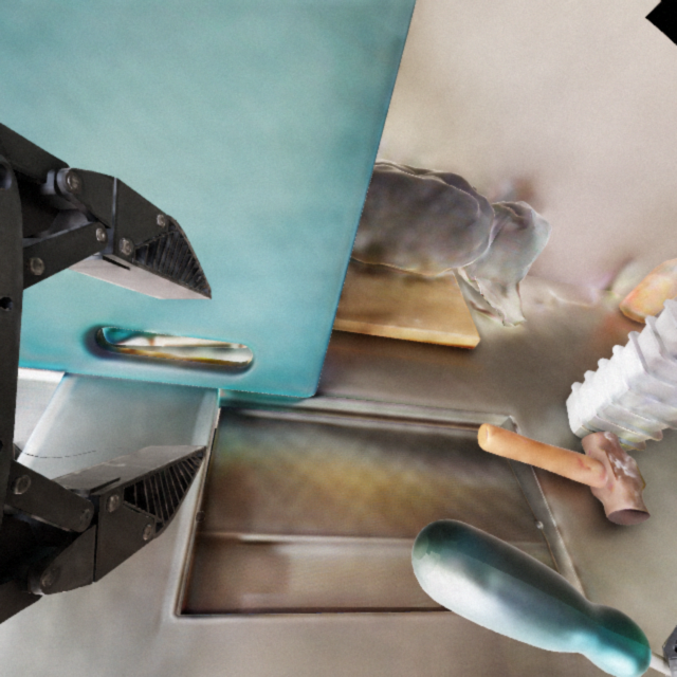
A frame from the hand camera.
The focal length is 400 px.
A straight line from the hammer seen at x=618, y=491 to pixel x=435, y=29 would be 18.8 inches long.
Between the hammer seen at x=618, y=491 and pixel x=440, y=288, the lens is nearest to the hammer seen at x=618, y=491.
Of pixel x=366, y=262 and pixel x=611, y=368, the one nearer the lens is pixel x=611, y=368.
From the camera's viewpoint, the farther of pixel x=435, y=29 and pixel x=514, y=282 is pixel x=514, y=282.
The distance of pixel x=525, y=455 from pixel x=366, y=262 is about 10.9 inches.
